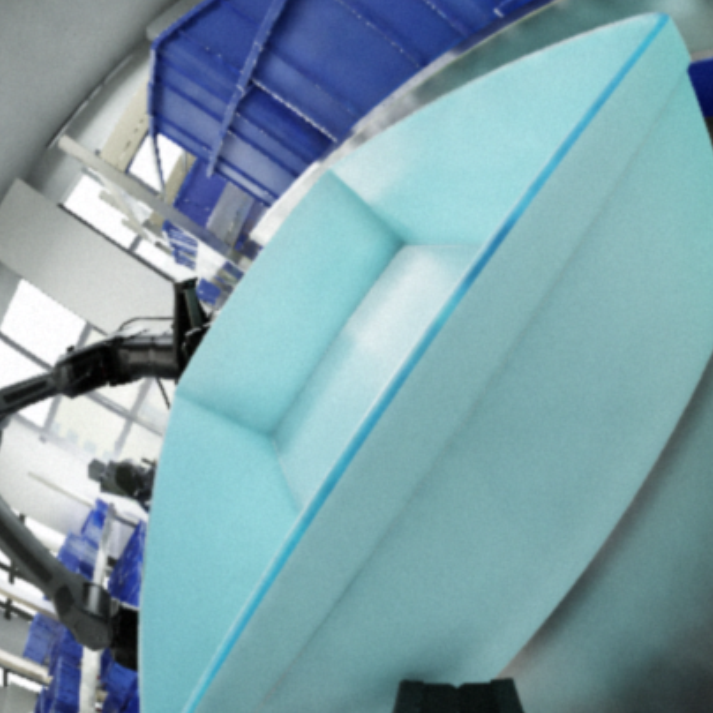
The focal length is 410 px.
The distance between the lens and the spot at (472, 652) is 8.9 centimeters.
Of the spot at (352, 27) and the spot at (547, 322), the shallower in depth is the spot at (547, 322).
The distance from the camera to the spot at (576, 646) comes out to 9.5 centimeters.
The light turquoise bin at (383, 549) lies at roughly 6.4 centimeters from the camera.
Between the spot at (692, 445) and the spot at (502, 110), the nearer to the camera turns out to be the spot at (692, 445).
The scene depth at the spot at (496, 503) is 7.3 centimeters.
